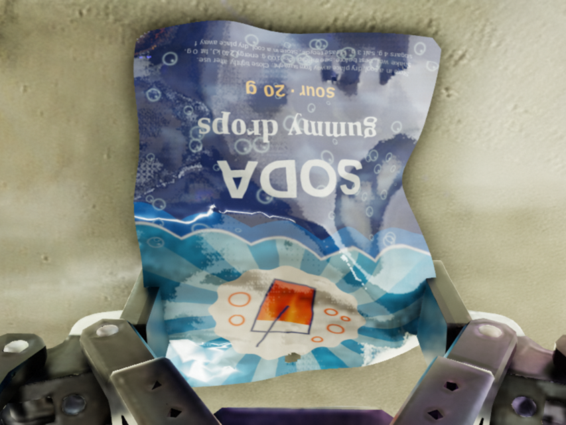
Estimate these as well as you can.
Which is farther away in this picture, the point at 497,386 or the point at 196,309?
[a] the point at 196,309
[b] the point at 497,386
[a] the point at 196,309

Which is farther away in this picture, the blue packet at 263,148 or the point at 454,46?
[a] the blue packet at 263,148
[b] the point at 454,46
[b] the point at 454,46

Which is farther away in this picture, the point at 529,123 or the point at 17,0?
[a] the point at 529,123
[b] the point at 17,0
[a] the point at 529,123

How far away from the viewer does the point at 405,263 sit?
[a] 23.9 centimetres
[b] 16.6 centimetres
[b] 16.6 centimetres

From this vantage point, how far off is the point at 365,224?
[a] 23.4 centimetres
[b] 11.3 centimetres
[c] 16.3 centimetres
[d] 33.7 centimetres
[c] 16.3 centimetres

